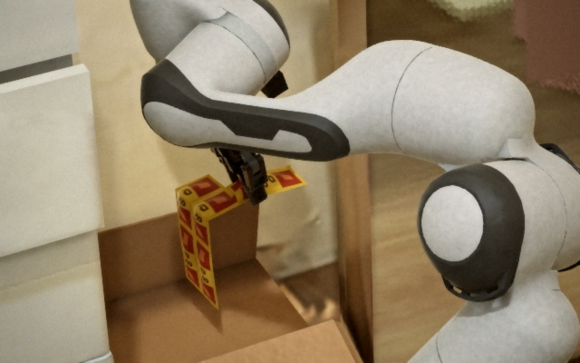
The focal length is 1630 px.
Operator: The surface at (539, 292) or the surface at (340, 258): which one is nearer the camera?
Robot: surface at (539, 292)
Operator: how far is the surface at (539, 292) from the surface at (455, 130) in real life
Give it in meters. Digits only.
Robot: 0.17
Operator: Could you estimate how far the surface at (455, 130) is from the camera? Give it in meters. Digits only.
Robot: 1.50
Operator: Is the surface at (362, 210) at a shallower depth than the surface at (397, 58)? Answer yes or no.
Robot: No.
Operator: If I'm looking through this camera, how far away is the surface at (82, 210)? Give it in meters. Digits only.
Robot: 1.60
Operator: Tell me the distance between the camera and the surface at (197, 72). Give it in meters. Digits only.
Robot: 1.67
